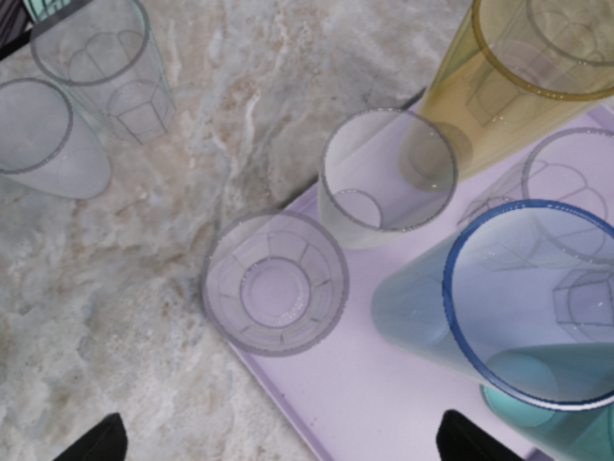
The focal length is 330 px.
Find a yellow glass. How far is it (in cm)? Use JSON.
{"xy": [515, 41], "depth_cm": 20.5}
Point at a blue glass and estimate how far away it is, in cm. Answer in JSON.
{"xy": [571, 328], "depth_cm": 15.9}
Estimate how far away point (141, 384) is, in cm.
26.5
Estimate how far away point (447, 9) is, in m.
0.327
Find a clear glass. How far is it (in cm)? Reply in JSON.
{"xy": [38, 142], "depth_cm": 27.9}
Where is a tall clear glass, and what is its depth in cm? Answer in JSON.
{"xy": [99, 71], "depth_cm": 28.5}
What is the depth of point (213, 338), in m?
0.271
